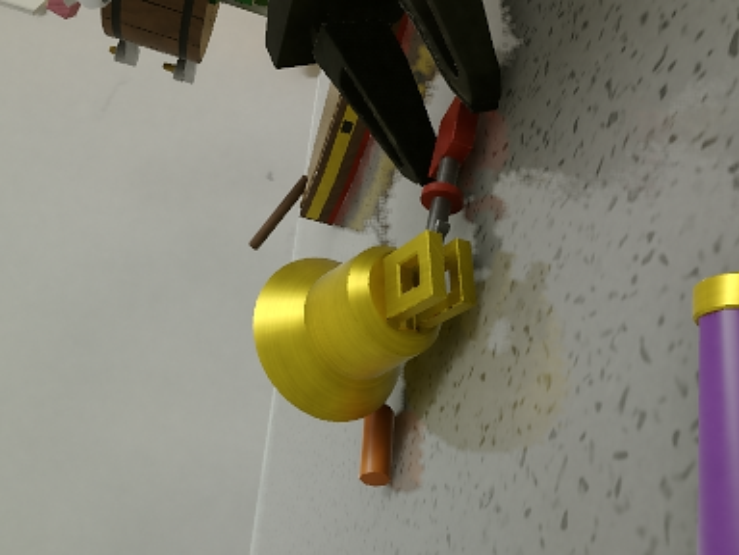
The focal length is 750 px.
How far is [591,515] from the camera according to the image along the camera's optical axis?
116 millimetres

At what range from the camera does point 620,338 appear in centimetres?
12.0

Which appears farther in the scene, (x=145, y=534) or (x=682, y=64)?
(x=145, y=534)

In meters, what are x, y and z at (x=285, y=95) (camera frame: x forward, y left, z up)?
(1.043, 0.116, 0.253)

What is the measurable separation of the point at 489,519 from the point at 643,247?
6.5 centimetres

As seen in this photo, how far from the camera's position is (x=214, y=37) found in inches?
44.11

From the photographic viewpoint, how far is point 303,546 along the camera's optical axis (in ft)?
1.09

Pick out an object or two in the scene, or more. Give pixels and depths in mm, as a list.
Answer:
- ship (330,158): 461 mm
- bell (320,347): 211 mm

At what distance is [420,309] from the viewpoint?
191 millimetres

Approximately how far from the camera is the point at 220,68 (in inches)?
41.08

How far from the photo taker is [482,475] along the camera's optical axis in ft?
0.53

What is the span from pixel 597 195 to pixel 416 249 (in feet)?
0.20

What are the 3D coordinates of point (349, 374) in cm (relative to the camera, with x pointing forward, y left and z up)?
(21.5, 0.6, -2.8)

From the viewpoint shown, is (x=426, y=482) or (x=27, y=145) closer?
(x=426, y=482)

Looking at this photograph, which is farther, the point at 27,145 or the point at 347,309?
the point at 27,145

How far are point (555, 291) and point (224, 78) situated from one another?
94.7 centimetres

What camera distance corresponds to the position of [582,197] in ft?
0.48

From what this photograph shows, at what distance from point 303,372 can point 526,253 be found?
7.9 cm
